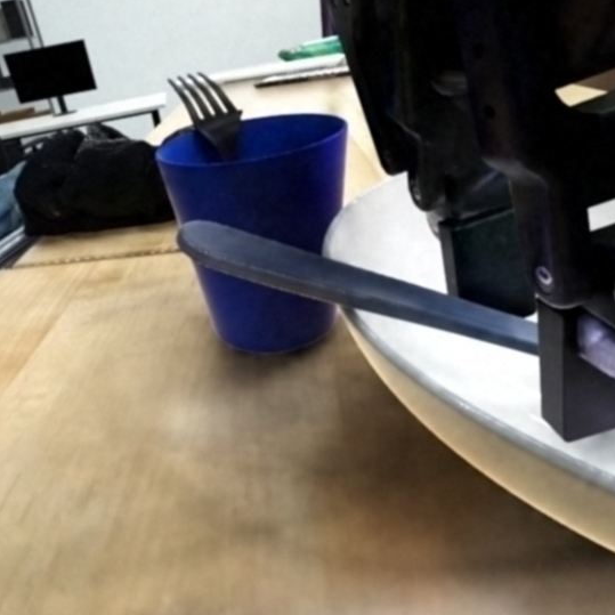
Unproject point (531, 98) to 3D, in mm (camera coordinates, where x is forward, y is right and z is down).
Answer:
(68, 30, -30)

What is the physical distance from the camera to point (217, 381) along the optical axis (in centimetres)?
20.3

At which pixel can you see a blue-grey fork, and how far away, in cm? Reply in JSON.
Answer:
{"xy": [278, 268], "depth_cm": 9.7}

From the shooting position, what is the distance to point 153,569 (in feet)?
0.45

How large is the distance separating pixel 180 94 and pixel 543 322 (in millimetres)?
194

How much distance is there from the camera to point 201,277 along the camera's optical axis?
0.20m

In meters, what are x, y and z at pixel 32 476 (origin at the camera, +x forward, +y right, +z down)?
(0.162, -0.107, 0.064)

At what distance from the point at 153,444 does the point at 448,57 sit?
15.9cm

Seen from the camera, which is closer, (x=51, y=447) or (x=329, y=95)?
(x=51, y=447)

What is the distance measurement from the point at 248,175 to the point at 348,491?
0.11 meters

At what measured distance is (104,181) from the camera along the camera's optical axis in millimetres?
341

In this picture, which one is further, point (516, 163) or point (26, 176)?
point (26, 176)

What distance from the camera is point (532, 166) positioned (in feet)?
0.24

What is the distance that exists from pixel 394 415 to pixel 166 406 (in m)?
0.09

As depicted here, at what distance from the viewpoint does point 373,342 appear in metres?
0.10

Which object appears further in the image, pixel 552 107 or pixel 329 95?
pixel 329 95

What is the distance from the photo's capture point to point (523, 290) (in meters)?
0.14

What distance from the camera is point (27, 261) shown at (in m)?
0.33

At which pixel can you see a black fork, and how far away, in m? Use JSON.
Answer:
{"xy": [212, 128], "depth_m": 0.212}
